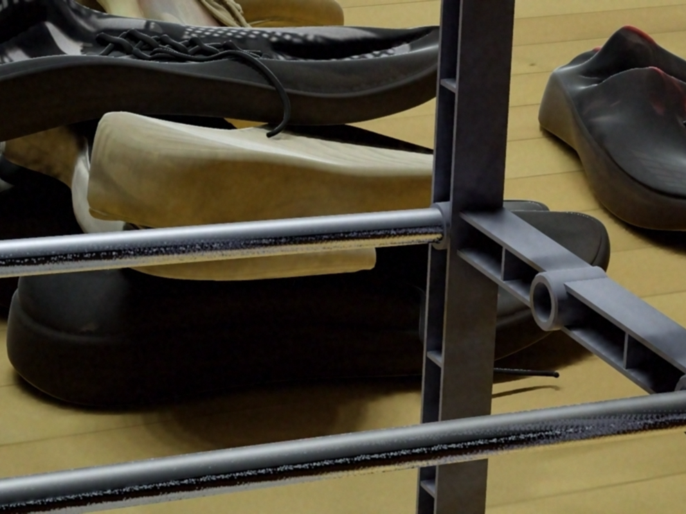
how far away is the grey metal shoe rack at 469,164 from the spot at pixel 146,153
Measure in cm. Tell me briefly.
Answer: It comes to 34.9 cm.
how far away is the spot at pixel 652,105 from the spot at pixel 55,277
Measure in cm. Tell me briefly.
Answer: It comes to 42.8 cm.
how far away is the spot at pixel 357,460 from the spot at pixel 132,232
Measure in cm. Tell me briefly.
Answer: It comes to 14.4 cm.
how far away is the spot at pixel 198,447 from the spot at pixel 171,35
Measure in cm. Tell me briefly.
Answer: It comes to 23.1 cm.
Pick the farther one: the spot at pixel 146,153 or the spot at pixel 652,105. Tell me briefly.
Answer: The spot at pixel 652,105, by depth.
